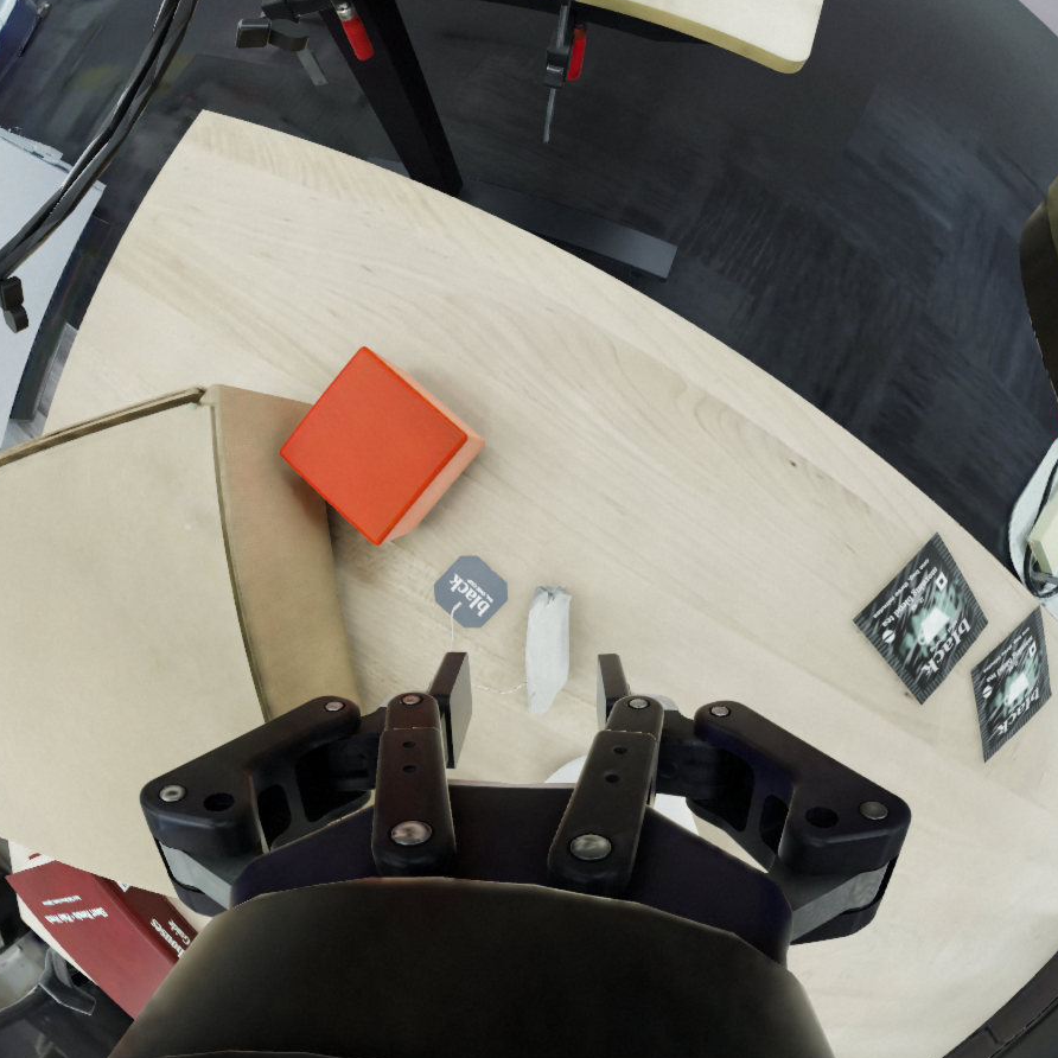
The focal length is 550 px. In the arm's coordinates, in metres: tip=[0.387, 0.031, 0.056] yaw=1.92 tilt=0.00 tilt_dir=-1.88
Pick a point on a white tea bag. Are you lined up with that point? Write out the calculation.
White tea bag: at (554, 606)
Spot straight below the gripper: (534, 661)
Offset right in the image ≈ 0.007 m
Offset up in the image ≈ 0.013 m
Image right, in the arm's axes = (cos(yaw), sin(yaw)) = (cos(1.92), sin(1.92)) = (-0.342, 0.940)
Image up, in the arm's axes = (-sin(yaw), cos(yaw)) = (-0.940, -0.342)
Move = offset right × image right + offset up × image up = 0.007 × (-0.342, 0.940) + 0.013 × (-0.940, -0.342) = (-0.015, 0.002) m
Target = tip + move = (0.387, 0.031) + (-0.015, 0.002) = (0.372, 0.033) m
Length of the move = √((-0.015)² + 0.002²) = 0.015 m
Lined up (within 0.02 m)? 0.015 < 0.02, so yes
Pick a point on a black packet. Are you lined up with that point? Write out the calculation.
Black packet: at (1024, 669)
Spot straight below the gripper: (534, 661)
Offset right in the image ≈ 0.293 m
Offset up in the image ≈ -0.047 m
Image right, in the arm's axes = (cos(yaw), sin(yaw)) = (cos(1.92), sin(1.92)) = (-0.342, 0.940)
Image up, in the arm's axes = (-sin(yaw), cos(yaw)) = (-0.940, -0.342)
Move = offset right × image right + offset up × image up = 0.293 × (-0.342, 0.940) + (-0.047) × (-0.940, -0.342) = (-0.056, 0.291) m
Target = tip + move = (0.387, 0.031) + (-0.056, 0.291) = (0.331, 0.322) m
Length of the move = √((-0.056)² + 0.291²) = 0.296 m
Lined up (within 0.02 m)? 0.296 ≥ 0.02, so no
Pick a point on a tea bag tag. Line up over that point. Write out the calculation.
Tea bag tag: at (470, 591)
Spot straight below the gripper: (534, 661)
Offset right in the image ≈ -0.029 m
Offset up in the image ≈ 0.013 m
Image right, in the arm's axes = (cos(yaw), sin(yaw)) = (cos(1.92), sin(1.92)) = (-0.342, 0.940)
Image up, in the arm's axes = (-sin(yaw), cos(yaw)) = (-0.940, -0.342)
Move = offset right × image right + offset up × image up = -0.029 × (-0.342, 0.940) + 0.013 × (-0.940, -0.342) = (-0.002, -0.032) m
Target = tip + move = (0.387, 0.031) + (-0.002, -0.032) = (0.385, -0.001) m
Length of the move = √((-0.002)² + (-0.032)²) = 0.032 m
Lined up to begin with (within 0.02 m)? 0.032 ≥ 0.02, so no
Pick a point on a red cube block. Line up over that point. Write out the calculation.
Red cube block: at (371, 406)
Spot straight below the gripper: (534, 661)
Offset right in the image ≈ -0.055 m
Offset up in the image ≈ 0.089 m
Image right, in the arm's axes = (cos(yaw), sin(yaw)) = (cos(1.92), sin(1.92)) = (-0.342, 0.940)
Image up, in the arm's axes = (-sin(yaw), cos(yaw)) = (-0.940, -0.342)
Move = offset right × image right + offset up × image up = -0.055 × (-0.342, 0.940) + 0.089 × (-0.940, -0.342) = (-0.065, -0.082) m
Target = tip + move = (0.387, 0.031) + (-0.065, -0.082) = (0.322, -0.051) m
Length of the move = √((-0.065)² + (-0.082)²) = 0.105 m
Lined up to begin with (within 0.02 m)? 0.105 ≥ 0.02, so no
